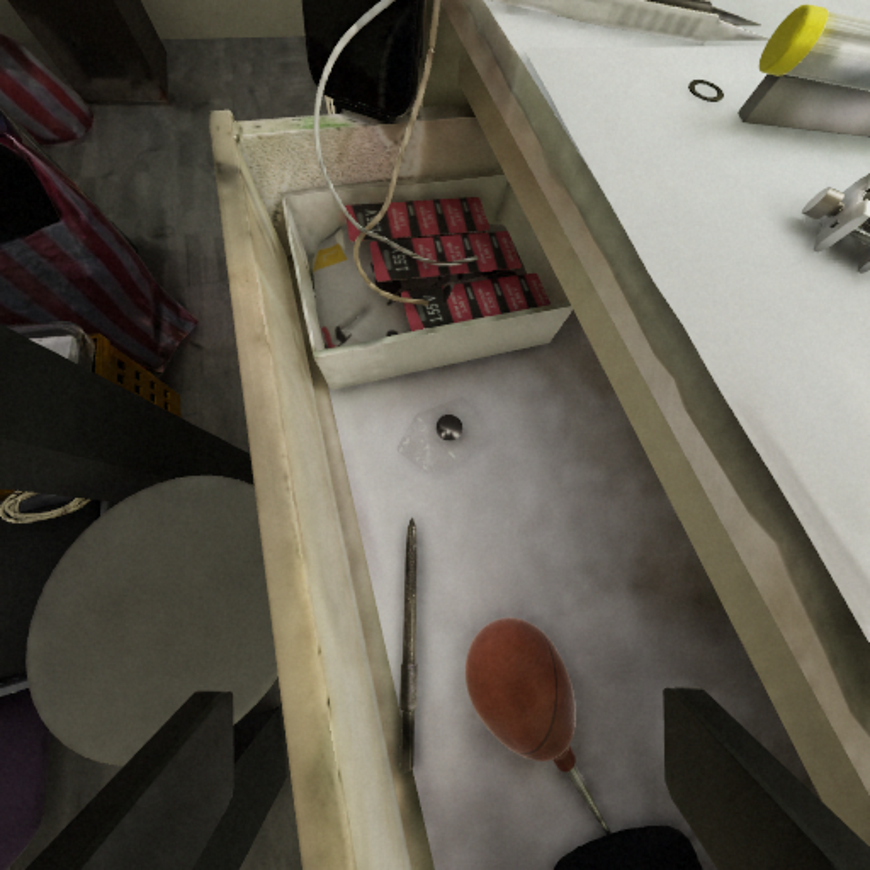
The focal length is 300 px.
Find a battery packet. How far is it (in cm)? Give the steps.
Location: (490, 257)
Edge pixels: (372, 262), (514, 249)
Apparent span = √((514 - 372)² + (262 - 249)²) = 143 px
Physical span ≈ 12.8 cm
Depth = focal length · physical span / apparent span = 300 · 12.8 / 143 = 26.9 cm
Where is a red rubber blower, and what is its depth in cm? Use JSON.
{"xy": [508, 678], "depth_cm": 16.2}
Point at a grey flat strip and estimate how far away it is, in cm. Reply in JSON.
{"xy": [763, 102], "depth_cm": 12.5}
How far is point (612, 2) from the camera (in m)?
0.148
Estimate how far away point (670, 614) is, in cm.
23.3
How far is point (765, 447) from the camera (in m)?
0.080
